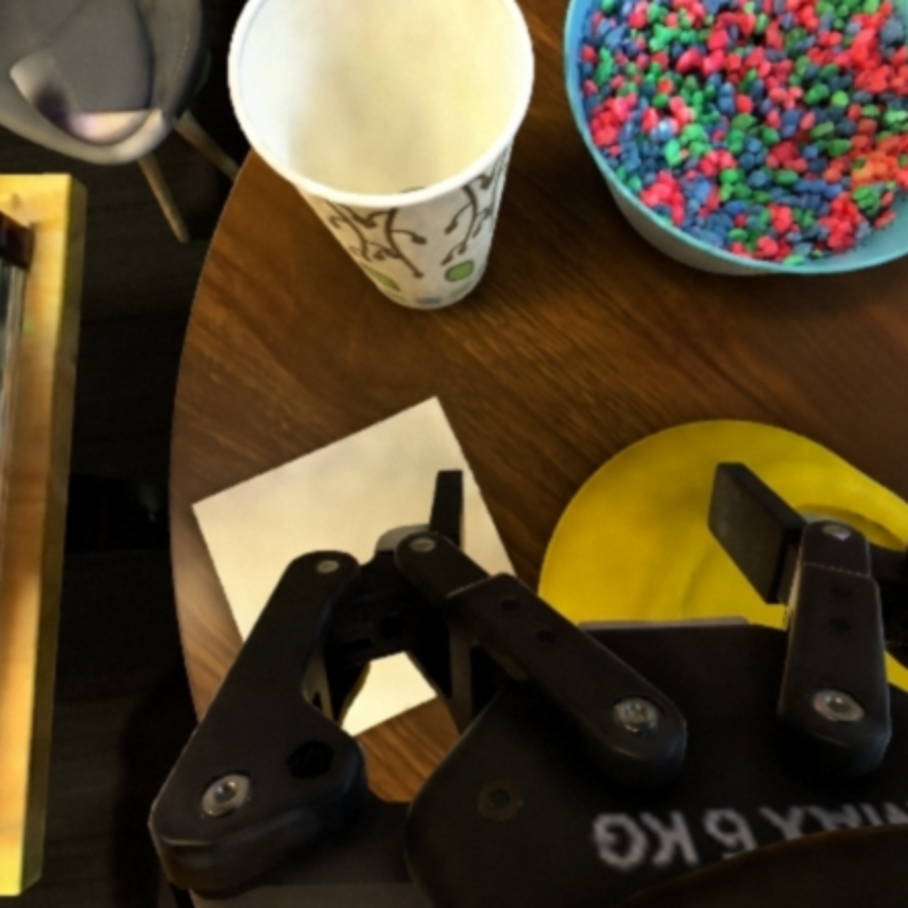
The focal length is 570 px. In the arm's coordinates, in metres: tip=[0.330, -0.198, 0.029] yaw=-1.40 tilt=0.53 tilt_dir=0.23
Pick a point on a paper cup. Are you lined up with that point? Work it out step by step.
Paper cup: at (395, 56)
Spot straight below the gripper: (549, 499)
Offset right in the image ≈ -0.057 m
Offset up in the image ≈ 0.158 m
Image right, in the arm's axes = (cos(yaw), sin(yaw)) = (cos(-1.40), sin(-1.40)) = (0.170, -0.985)
Image up, in the arm's axes = (-sin(yaw), cos(yaw)) = (0.985, 0.170)
Move = offset right × image right + offset up × image up = -0.057 × (0.170, -0.985) + 0.158 × (0.985, 0.170) = (0.146, 0.083) m
Target = tip + move = (0.330, -0.198) + (0.146, 0.083) = (0.476, -0.115) m
Distance to move = √(0.146² + 0.083²) = 0.168 m
Lined up (within 0.02 m)? 0.168 ≥ 0.02, so no
